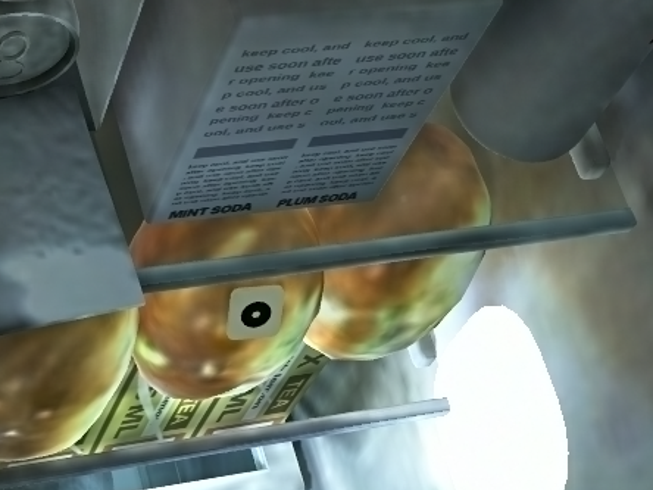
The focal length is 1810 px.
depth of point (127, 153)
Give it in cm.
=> approximately 59.0 cm
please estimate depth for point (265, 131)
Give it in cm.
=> approximately 54.8 cm
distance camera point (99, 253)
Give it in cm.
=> approximately 55.9 cm
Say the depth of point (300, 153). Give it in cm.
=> approximately 56.8 cm
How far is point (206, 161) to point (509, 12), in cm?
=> approximately 11.7 cm
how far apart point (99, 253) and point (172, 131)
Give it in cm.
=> approximately 4.6 cm
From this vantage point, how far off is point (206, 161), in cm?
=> approximately 55.4 cm
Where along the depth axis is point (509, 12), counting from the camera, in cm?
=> approximately 59.7 cm
